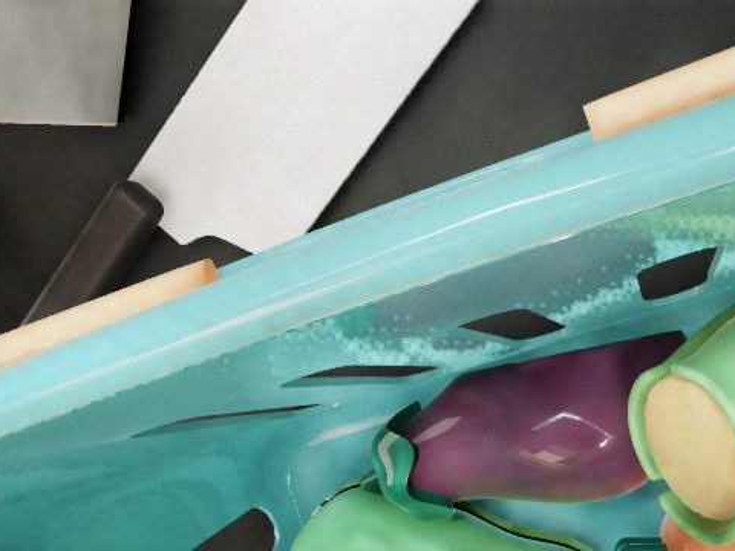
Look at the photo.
**Question:** Depth to the green toy vegetable at <550, 539>, please. Round it.
**Answer:** 20 centimeters.

**Question:** What is the range offset of the spot at <152, 0> behind the spot at <582, 334>? Round it.
**Answer:** 3 centimeters.

**Question:** How far from the camera would you say the purple toy eggplant at <473, 441> is? Round it.
**Answer:** 18 centimeters.

